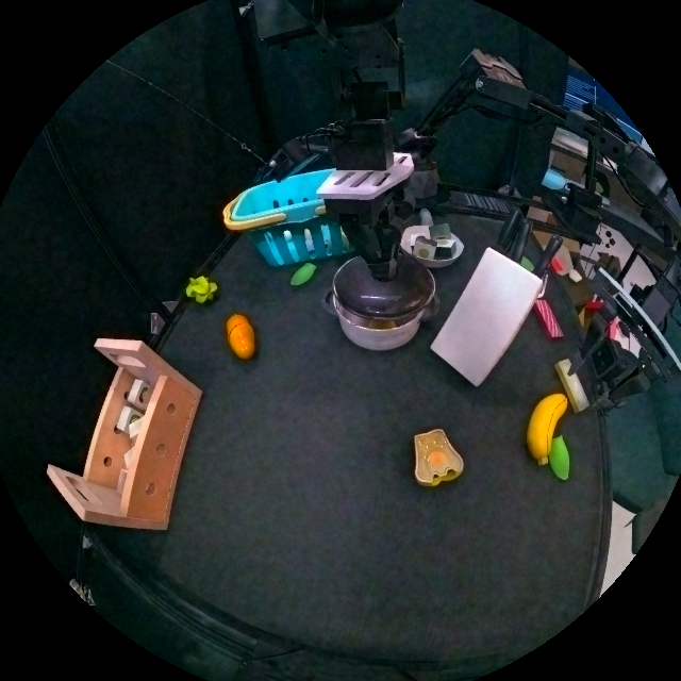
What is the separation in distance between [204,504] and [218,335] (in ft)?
0.845

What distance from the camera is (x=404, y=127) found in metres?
0.542

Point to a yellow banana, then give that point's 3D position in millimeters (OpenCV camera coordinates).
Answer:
(549, 418), at (231, 86, 201)

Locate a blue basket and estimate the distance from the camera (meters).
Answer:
(244,210), 0.399 meters

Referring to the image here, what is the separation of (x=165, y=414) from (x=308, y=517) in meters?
0.202

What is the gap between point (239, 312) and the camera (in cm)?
40.2

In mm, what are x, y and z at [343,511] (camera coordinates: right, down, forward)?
(3, 174, 216)

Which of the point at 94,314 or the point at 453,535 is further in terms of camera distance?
the point at 94,314

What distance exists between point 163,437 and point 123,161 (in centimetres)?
43.6

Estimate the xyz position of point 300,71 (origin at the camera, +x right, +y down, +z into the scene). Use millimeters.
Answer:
(-109, -733, 397)

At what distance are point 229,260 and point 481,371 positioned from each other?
53.0cm

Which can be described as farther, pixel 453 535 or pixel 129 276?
pixel 129 276

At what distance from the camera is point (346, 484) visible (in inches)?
9.16

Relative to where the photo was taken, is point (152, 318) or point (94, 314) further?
point (152, 318)

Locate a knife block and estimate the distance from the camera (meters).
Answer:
(487, 335), 0.233 meters

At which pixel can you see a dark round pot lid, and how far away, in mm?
[370, 297], 265 mm

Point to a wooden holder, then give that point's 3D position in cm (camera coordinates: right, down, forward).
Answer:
(154, 448), at (-21.5, 12.5, 21.7)

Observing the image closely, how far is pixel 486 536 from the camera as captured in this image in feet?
0.565

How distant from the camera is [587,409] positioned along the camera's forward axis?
0.219 m

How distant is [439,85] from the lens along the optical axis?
398mm

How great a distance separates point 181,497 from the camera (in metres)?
0.230

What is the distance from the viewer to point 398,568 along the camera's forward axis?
17.1 centimetres
